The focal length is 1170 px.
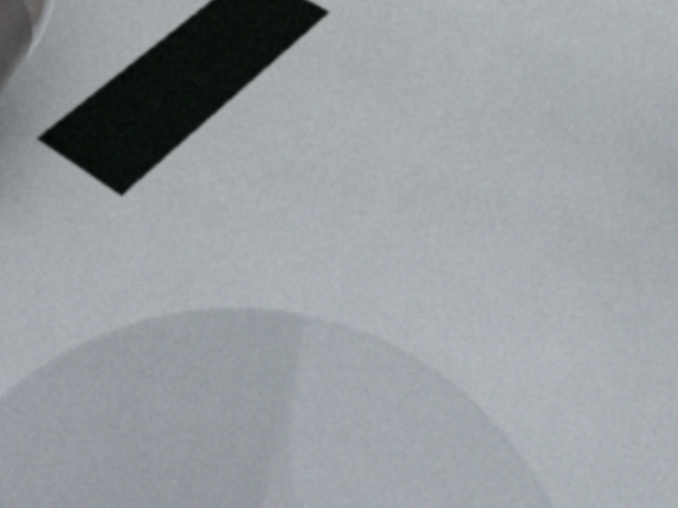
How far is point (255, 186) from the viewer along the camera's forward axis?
0.956ft

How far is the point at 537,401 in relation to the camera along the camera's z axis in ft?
0.87

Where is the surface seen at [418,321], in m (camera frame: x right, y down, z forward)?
(0.018, 0.015, 0.274)

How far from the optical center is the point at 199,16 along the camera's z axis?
32.2 centimetres

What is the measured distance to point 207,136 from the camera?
11.76 inches

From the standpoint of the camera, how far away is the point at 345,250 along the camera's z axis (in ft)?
0.93

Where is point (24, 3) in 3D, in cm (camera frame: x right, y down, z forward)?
(-7.4, -5.9, 27.0)

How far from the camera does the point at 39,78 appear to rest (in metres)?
0.30

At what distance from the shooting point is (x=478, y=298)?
0.28 metres

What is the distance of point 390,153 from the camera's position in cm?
30.1

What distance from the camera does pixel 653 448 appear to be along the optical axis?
0.858 feet
